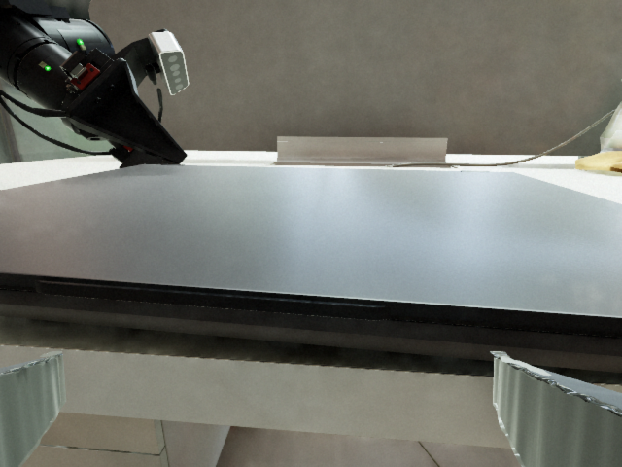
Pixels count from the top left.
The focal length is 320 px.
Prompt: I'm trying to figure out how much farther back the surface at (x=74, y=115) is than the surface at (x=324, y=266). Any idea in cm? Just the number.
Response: 14.6

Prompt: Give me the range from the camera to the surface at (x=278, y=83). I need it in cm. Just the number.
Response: 70.7

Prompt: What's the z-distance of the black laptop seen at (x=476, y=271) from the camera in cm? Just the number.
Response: 8.9

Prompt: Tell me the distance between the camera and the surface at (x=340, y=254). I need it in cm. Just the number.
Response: 10.1

